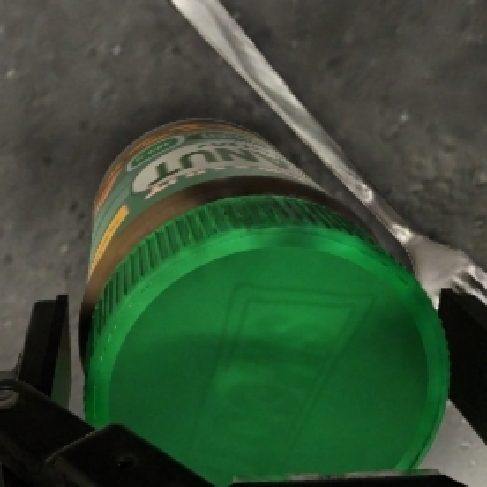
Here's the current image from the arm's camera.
To have my jaws aim straight at the silver fork, which way in my camera view: up or down?
=> In the camera picture, the vertical way to aim at the silver fork is up.
Along the gripper's pointing direction, would the silver fork lie beyond a 0.05 m advance?
=> yes
how far from the point at (115, 22) are the gripper tips right now
(in m) A rough figure will do.
=> The point at (115, 22) sits 0.11 m from the gripper's fingertips.
